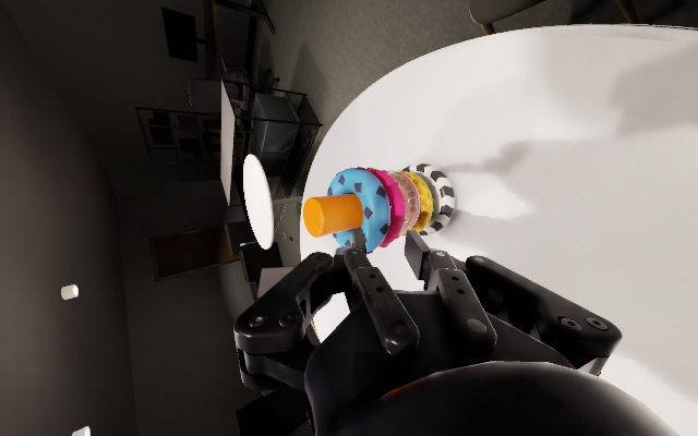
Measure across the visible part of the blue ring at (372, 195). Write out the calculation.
Real span ~ 8.6 cm
Edge pixels: (340, 171), (386, 235)
Span in the image = sqrt((386 - 340)**2 + (235 - 171)**2) = 79 px
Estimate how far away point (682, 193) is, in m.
0.159
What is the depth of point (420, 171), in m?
0.302
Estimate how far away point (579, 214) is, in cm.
20.3
